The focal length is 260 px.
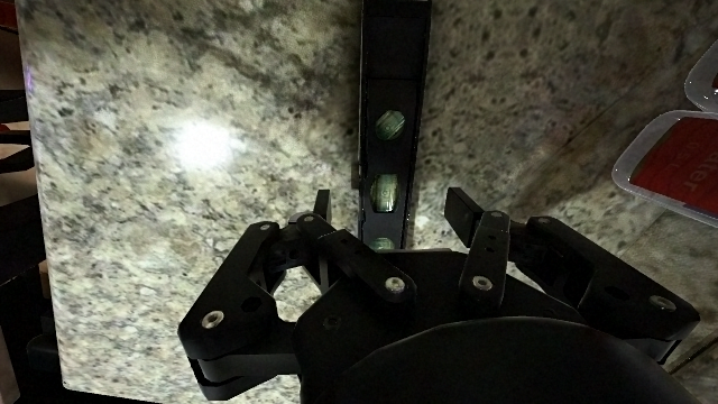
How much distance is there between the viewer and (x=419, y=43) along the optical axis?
0.490 feet

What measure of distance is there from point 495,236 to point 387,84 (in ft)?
0.36

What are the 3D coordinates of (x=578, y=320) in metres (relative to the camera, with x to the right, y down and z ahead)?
(0.060, 0.033, 0.070)

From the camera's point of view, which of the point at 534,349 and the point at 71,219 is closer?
the point at 534,349

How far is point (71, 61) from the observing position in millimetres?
153

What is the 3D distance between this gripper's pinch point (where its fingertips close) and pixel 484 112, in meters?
0.09

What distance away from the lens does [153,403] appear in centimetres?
94.8

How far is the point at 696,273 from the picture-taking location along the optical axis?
19.1cm

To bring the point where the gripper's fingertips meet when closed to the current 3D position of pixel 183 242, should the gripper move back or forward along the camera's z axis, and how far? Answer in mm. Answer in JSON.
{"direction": "forward", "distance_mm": 37}

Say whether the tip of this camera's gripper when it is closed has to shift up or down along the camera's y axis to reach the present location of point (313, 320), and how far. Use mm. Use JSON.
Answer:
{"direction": "down", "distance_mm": 37}

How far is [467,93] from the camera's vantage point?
0.17 meters

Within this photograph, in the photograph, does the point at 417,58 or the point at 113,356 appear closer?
the point at 417,58

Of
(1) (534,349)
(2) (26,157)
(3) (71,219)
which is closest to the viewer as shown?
(1) (534,349)

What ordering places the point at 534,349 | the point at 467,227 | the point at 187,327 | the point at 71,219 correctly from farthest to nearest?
the point at 71,219 > the point at 467,227 > the point at 187,327 > the point at 534,349

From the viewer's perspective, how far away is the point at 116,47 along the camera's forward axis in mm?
151

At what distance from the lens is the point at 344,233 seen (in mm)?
98

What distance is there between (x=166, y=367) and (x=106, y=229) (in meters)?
0.17

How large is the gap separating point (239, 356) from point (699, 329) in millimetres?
300

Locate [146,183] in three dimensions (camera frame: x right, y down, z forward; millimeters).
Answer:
(-155, -14, 187)

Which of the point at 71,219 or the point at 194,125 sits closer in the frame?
the point at 194,125

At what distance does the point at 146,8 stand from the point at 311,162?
0.408 feet

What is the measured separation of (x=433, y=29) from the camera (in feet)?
0.51

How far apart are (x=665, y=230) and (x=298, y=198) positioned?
0.30m

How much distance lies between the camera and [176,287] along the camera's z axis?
0.748ft

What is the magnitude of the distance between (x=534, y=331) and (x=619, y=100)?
22.8 cm

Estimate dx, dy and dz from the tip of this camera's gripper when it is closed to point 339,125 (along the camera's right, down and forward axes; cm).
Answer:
(-3.2, -4.9, 0.3)

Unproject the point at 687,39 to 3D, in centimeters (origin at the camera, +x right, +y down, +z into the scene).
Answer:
(21.1, -10.4, 16.4)
